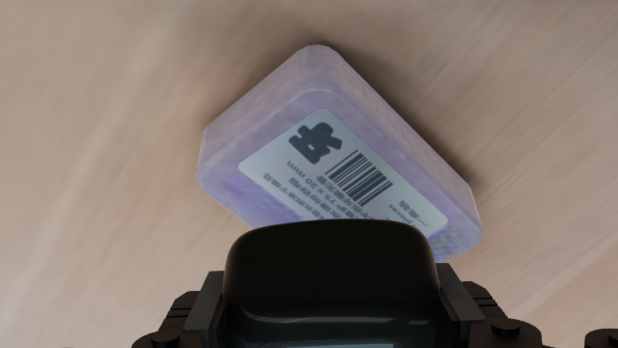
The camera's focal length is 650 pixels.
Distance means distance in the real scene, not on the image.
1. Measure point (533, 225) to point (388, 27), straight line. Tell me briefly.
The distance from point (533, 225) to point (388, 27) is 103 millimetres.
2. Measure point (98, 165) to point (602, 107), straight line. Tell me briefly.
The distance from point (98, 165) to point (602, 107) is 167 millimetres.
3. Measure point (12, 318) to point (297, 40), straight line. Tell me briefly.
The distance from point (12, 318) to point (297, 40) is 181 millimetres.
4. how far away is point (12, 318) from the camera in this shot
Use a full sentence.
From the viewpoint of this photo, point (12, 318) is 276 millimetres away.
5. camera to point (388, 27) distance pls
Tell me briefly.
Point (388, 27) is at a depth of 188 millimetres.
6. Quick one: depth of point (533, 225)? Use a full sentence.
The distance between the camera and point (533, 225) comes out to 243 millimetres.
